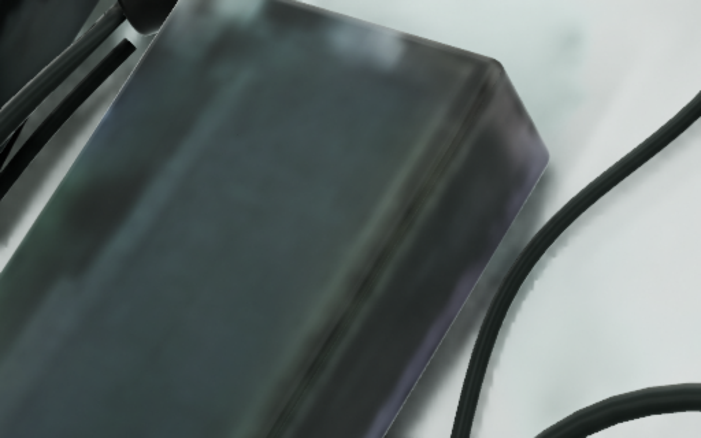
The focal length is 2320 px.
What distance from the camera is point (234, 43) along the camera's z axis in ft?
1.71

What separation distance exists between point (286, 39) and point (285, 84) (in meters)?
0.01

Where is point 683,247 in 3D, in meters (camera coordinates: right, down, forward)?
(0.072, 0.006, 0.500)

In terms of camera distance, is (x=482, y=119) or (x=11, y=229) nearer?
(x=482, y=119)

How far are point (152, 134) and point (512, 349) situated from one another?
3.66 inches

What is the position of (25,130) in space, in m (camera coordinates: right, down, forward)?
(-0.082, -0.022, 0.583)

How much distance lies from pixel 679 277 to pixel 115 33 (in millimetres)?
170

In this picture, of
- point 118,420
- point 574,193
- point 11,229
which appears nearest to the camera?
point 118,420

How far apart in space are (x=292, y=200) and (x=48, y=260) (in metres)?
0.06

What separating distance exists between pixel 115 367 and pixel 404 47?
0.305 ft

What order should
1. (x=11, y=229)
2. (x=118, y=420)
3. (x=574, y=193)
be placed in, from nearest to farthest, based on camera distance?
1. (x=118, y=420)
2. (x=574, y=193)
3. (x=11, y=229)

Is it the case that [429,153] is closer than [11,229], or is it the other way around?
[429,153]

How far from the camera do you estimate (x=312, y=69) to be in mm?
508

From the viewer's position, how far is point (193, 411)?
0.47 m

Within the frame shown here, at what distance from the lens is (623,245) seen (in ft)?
1.66

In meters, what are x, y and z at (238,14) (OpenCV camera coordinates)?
(-0.025, -0.046, 0.523)

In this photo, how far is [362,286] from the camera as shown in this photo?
47.6 centimetres

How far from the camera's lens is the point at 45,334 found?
498mm

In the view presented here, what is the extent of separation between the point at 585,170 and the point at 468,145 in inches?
1.58

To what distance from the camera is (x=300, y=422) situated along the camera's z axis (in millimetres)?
472

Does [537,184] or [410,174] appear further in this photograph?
[537,184]

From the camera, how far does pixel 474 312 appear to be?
0.51 m

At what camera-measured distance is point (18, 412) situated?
0.49m
